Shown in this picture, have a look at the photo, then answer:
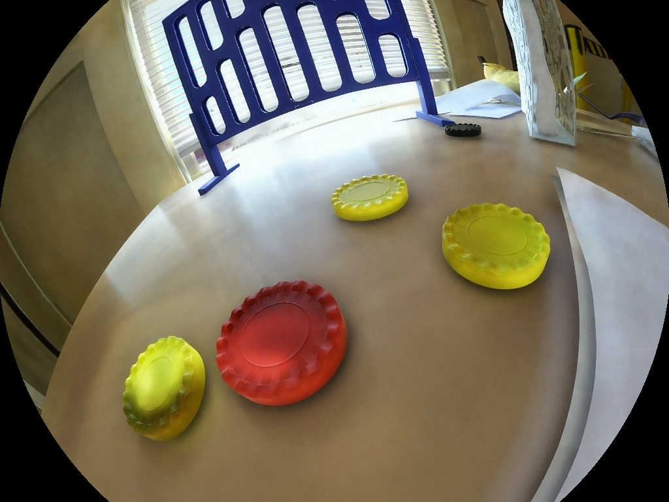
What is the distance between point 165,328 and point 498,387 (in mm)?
99

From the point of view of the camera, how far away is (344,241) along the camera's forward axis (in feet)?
0.254

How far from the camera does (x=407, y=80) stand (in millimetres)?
181

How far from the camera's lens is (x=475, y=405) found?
2.8cm

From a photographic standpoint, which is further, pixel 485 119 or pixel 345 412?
pixel 485 119

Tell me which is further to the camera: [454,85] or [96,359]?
[454,85]

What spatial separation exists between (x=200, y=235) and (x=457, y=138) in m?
0.192

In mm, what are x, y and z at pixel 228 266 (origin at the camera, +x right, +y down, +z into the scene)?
(-43, 6, 87)

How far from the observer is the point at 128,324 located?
7.5 centimetres

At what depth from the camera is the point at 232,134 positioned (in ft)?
0.752

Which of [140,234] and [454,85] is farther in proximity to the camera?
[454,85]

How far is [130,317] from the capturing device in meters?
0.079

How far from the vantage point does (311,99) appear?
20.3 cm

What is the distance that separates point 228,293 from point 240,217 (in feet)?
0.220

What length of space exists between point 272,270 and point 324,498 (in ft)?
0.218

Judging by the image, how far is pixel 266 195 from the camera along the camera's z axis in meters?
0.144

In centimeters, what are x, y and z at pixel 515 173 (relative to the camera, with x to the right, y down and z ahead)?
(8.6, -3.7, 8.3)
